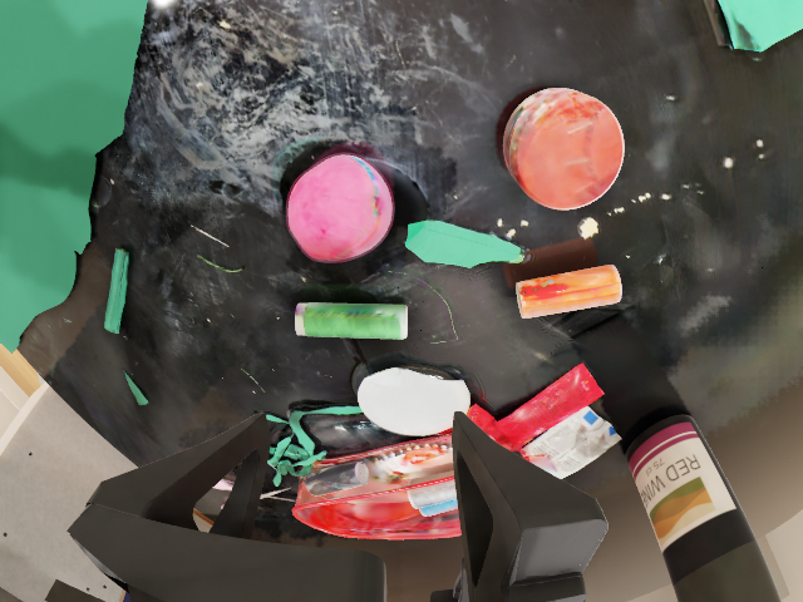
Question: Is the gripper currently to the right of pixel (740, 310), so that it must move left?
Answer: No

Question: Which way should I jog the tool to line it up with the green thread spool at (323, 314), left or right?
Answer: Left

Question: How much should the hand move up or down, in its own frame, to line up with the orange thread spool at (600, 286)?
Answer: Up: 3.9 cm

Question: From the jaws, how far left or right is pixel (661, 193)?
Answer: Right: 14.9 cm

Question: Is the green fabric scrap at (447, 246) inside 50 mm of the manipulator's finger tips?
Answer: No

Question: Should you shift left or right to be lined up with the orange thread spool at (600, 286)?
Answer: Right

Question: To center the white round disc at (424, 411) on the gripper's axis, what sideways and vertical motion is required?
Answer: Right: 3.1 cm / down: 5.7 cm

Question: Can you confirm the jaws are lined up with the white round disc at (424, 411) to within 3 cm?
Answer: No

